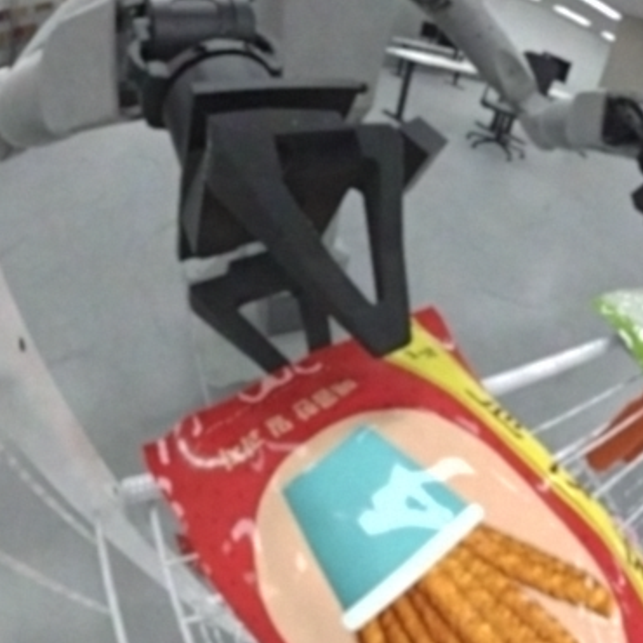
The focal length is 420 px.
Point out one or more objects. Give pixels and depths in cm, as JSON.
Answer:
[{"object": "red snack bag", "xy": [416, 638], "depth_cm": 7.8}]

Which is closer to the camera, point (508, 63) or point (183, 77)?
point (183, 77)

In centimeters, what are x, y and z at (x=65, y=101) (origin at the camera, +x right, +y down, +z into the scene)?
(-18.6, -15.7, 23.2)

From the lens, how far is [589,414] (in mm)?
1291

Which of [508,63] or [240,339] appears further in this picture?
[508,63]

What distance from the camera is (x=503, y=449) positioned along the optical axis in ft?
0.392

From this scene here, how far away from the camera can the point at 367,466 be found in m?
0.115

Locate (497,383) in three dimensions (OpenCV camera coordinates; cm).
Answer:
(9.3, 3.2, 20.5)

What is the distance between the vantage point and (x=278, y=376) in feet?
0.554

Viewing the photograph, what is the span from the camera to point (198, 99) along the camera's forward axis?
0.389 feet

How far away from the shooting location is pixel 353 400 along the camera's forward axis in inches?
5.66

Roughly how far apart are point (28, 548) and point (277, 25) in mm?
1272

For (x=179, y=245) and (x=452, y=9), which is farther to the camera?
(x=452, y=9)

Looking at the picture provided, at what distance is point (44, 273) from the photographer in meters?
1.588

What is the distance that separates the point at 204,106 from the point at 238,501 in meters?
0.126

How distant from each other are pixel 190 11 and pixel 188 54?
0.050 meters

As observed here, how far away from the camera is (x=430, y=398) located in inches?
5.41

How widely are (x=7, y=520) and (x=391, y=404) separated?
4.039ft
